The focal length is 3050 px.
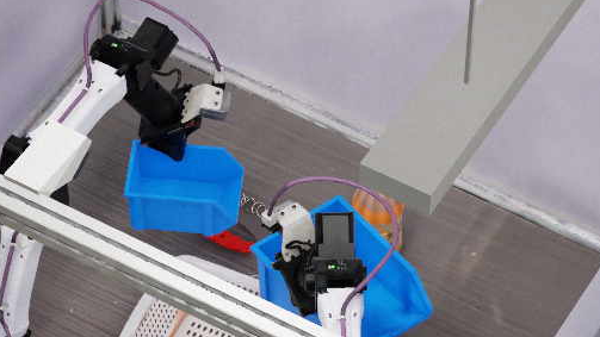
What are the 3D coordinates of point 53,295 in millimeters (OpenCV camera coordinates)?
(-388, 201, 4794)

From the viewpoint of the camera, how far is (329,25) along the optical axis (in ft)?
16.090

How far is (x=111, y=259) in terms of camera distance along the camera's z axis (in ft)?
11.805

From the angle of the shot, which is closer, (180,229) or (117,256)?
(117,256)

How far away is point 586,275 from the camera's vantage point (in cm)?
482.8

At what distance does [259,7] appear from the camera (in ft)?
16.310

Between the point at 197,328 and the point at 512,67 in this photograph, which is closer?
the point at 512,67

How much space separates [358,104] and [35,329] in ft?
2.208

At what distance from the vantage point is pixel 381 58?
4893mm

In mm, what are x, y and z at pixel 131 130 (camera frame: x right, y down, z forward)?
(-277, -63, 5013)

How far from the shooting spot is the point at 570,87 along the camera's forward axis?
468.9cm

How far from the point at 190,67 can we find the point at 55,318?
56.3cm

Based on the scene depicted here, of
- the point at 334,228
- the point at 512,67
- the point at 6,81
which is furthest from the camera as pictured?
the point at 6,81

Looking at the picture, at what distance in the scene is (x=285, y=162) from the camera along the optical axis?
4.972m

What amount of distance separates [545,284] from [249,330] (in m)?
1.348

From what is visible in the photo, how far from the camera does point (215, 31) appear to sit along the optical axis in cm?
508.2

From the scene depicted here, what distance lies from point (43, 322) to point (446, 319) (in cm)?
63.0
